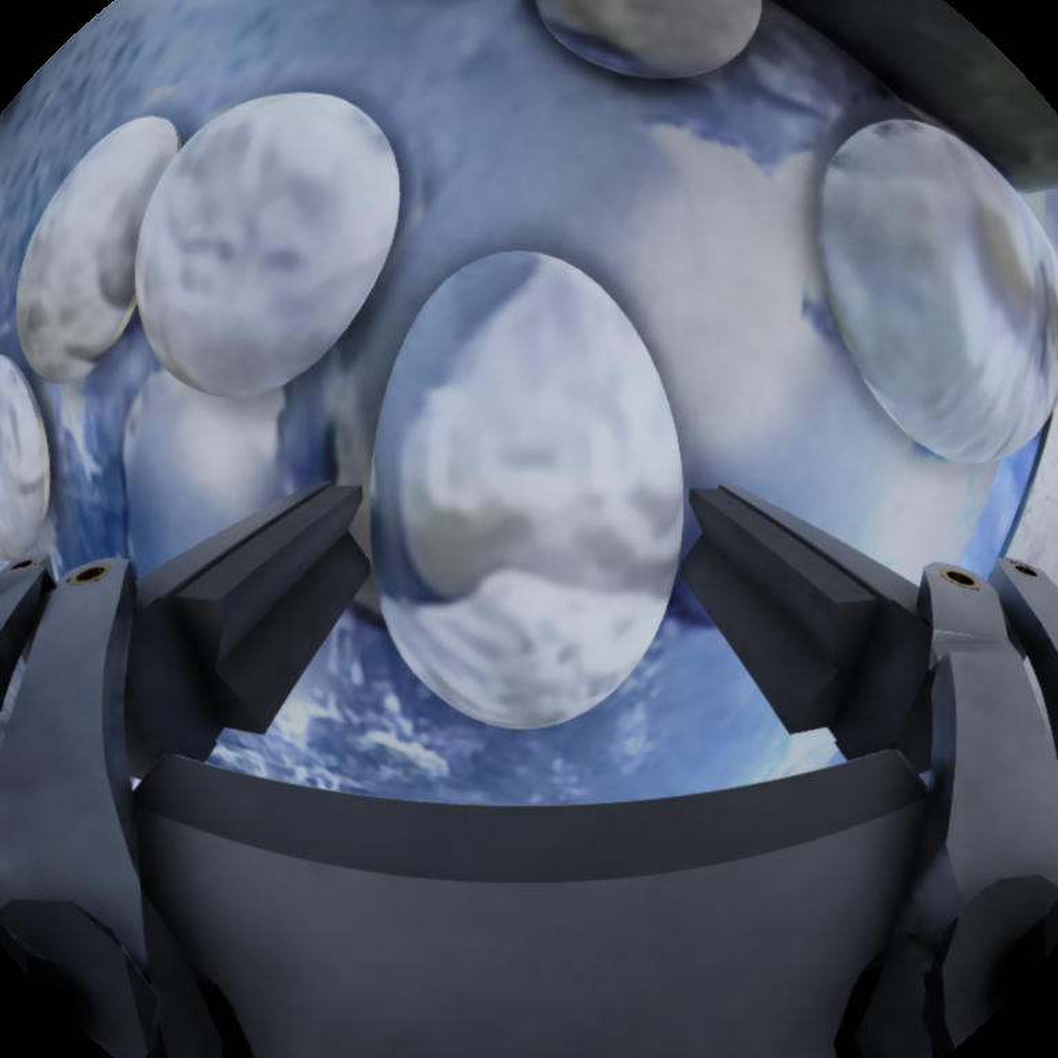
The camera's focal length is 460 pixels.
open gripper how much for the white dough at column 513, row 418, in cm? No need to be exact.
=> 7 centimeters
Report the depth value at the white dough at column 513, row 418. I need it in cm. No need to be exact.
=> 9 centimeters
